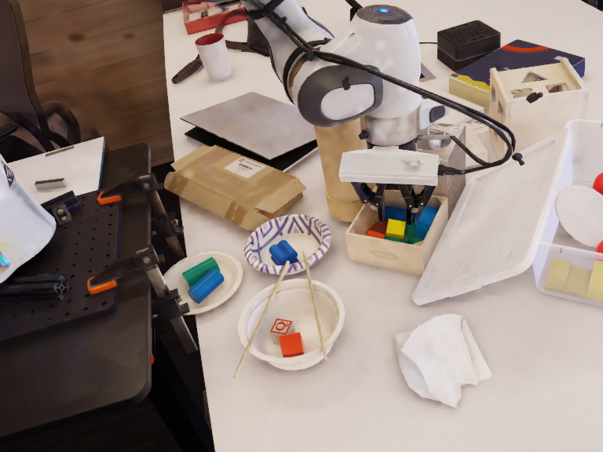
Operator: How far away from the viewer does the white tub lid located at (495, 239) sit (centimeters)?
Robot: 81.9 cm
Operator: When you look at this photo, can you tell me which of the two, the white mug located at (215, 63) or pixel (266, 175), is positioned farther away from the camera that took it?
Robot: the white mug located at (215, 63)
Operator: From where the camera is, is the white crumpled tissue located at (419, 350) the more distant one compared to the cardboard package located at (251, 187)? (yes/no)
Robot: no
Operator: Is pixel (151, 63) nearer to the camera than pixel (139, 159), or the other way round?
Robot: pixel (139, 159)
